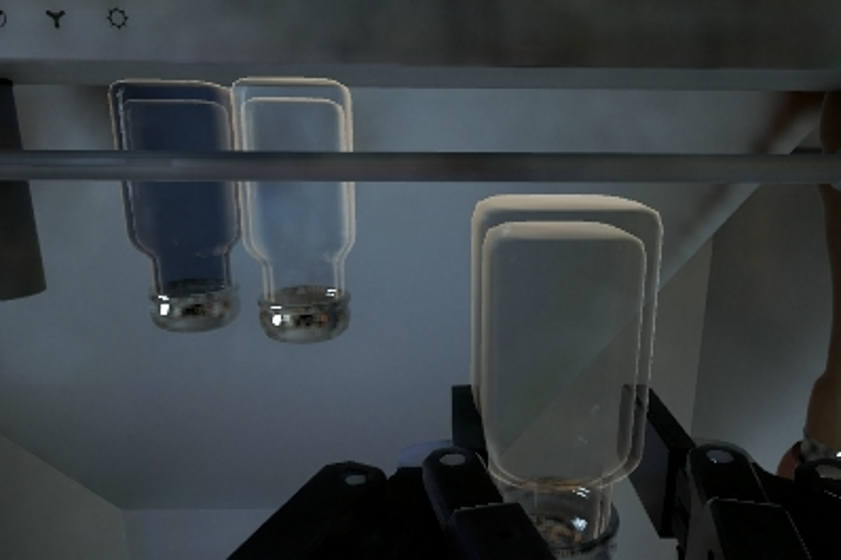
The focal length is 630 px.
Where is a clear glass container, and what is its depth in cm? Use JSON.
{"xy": [561, 347], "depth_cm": 13.3}
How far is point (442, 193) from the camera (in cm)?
30.5
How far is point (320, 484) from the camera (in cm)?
11.3
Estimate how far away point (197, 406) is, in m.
0.41
